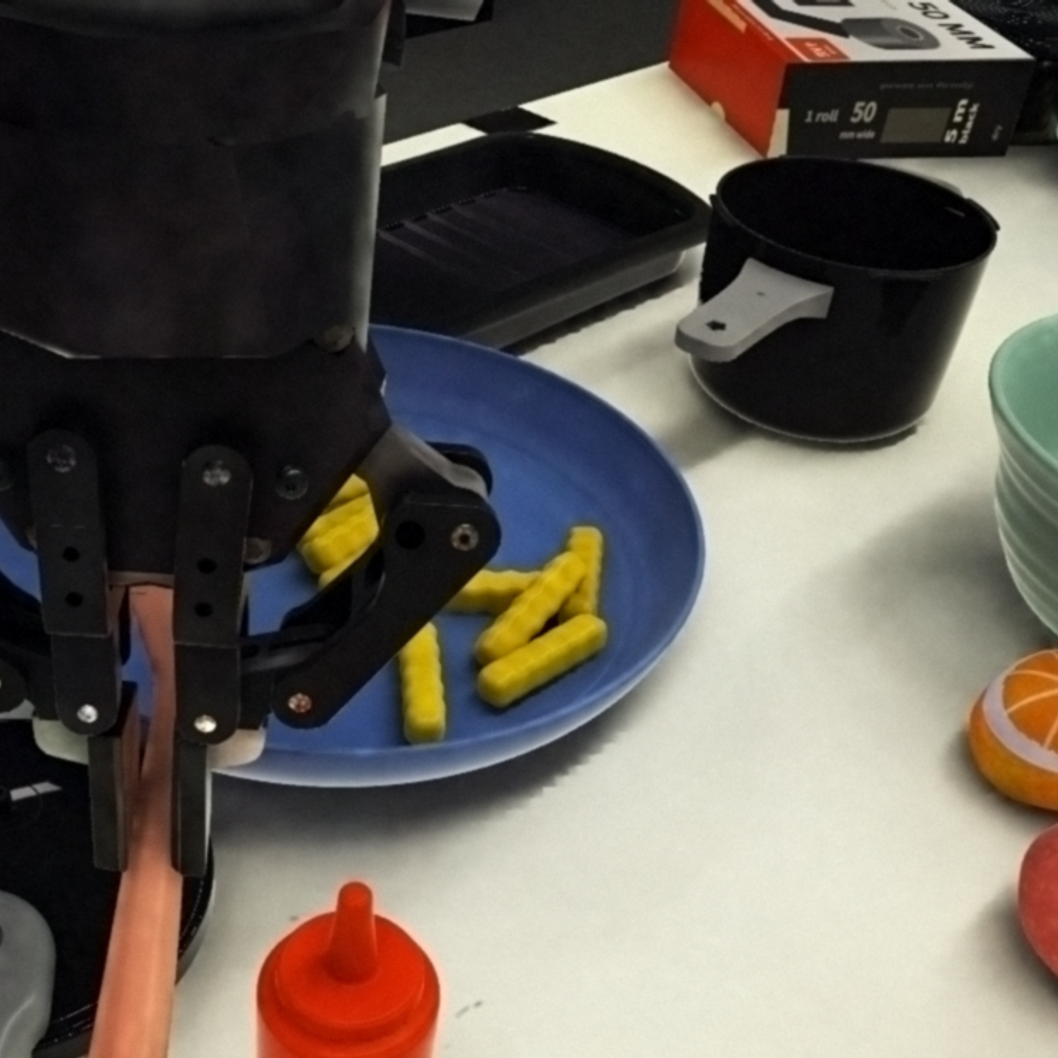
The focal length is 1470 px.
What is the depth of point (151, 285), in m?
0.214
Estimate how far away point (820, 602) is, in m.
0.531
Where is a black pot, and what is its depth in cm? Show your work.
Position in the image: (880, 282)
Endpoints: (702, 265), (962, 330)
Span in the image = √((962 - 702)² + (330 - 265)²) = 268 px
Real span ≈ 10.7 cm
Distance from the camera = focal length · real span / span in the image = 1470 · 10.7 / 268 = 58.7 cm
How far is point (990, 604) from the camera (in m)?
0.537
